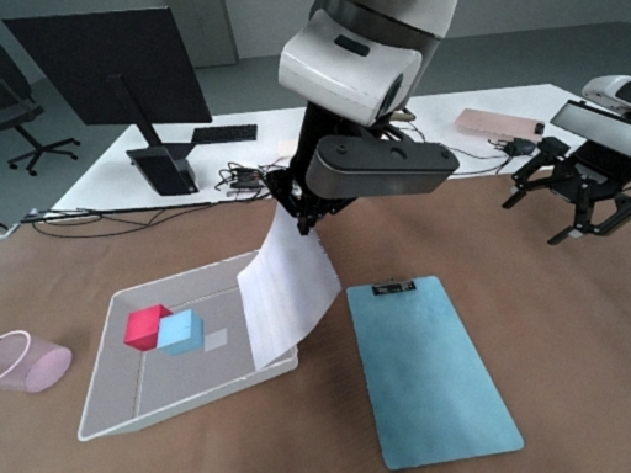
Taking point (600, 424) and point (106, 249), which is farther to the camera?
point (106, 249)

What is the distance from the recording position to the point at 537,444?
14.45 inches

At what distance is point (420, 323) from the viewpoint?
1.618ft

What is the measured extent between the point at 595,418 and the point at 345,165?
613mm

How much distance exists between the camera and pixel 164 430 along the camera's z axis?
40.3 cm

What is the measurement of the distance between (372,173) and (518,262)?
644 mm

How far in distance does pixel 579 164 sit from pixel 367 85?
1.402 feet

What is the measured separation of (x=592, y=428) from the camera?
0.376 metres

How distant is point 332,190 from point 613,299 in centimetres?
75.0

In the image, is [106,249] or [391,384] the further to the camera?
[106,249]

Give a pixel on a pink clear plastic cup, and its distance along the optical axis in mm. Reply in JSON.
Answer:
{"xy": [22, 359], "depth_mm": 402}

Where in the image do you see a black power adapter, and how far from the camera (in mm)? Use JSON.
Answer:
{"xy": [523, 144], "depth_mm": 856}

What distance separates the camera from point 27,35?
72.6cm

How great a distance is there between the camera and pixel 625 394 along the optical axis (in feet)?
1.314

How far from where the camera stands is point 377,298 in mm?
534

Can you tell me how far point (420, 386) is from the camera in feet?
1.383

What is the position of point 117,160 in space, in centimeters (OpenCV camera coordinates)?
(-86.5, -33.1, 101.4)

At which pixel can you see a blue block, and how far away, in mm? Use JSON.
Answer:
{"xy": [170, 336], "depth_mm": 443}

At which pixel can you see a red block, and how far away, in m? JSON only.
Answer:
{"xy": [134, 335], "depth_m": 0.446}

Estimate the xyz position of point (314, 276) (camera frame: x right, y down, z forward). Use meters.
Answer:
(-0.001, 0.055, 0.317)

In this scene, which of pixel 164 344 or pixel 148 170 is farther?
pixel 148 170
